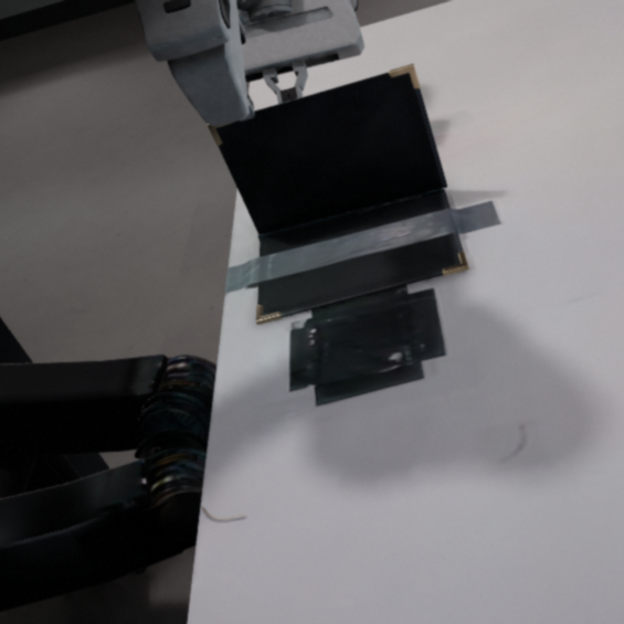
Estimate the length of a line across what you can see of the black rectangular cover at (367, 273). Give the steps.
True size ≈ 23.0 cm
Edge pixels: (256, 311), (460, 243)
Apparent size = √((460 - 256)² + (311 - 243)²) = 215 px
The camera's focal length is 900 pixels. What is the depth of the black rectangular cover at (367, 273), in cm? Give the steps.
Distance = focal length × true size / apparent size = 900 × 23.0 / 215 = 96.3 cm
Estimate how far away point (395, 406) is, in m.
0.802
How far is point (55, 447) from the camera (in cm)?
132.1
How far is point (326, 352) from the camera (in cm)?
88.3
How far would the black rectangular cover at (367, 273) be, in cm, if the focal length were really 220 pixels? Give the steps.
Distance = focal length × true size / apparent size = 220 × 23.0 / 215 = 23.5 cm
